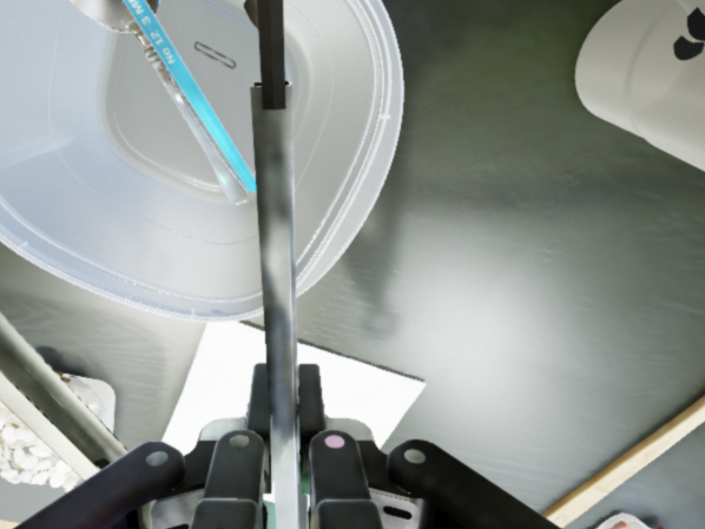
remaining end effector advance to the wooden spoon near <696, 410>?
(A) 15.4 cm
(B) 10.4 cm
(A) 15.4 cm
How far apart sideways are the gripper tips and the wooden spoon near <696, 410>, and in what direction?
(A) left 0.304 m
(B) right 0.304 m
(B) right 0.304 m
